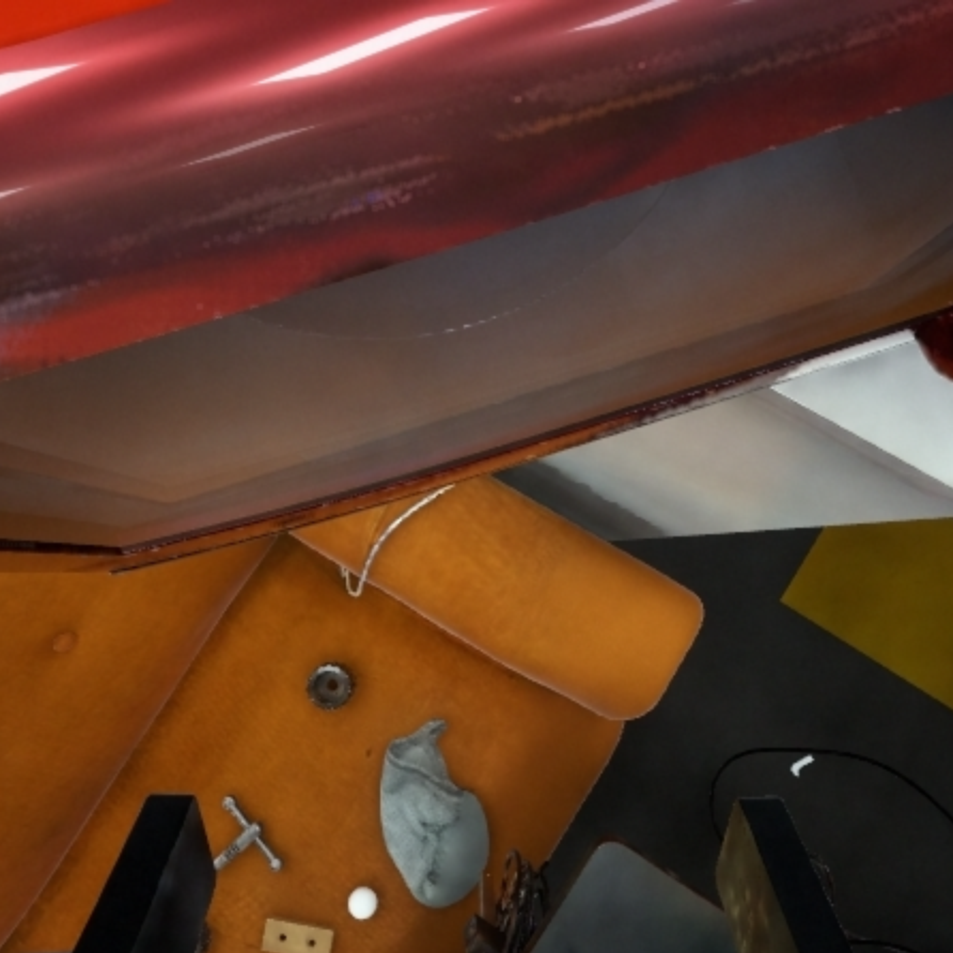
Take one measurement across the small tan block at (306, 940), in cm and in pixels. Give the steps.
True size ≈ 8.6 cm
Edge pixels: (265, 932), (331, 945)
Size in the image = √((331 - 265)² + (945 - 932)²) = 67 px
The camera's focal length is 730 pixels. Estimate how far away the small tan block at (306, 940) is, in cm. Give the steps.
Depth = focal length · true size / size in the image = 730 · 8.6 / 67 = 93.7 cm
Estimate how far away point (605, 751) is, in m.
0.99
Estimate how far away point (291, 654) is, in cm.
97.4
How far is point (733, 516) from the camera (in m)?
0.63
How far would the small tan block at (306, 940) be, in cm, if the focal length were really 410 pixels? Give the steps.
Depth = focal length · true size / size in the image = 410 · 8.6 / 67 = 52.6 cm
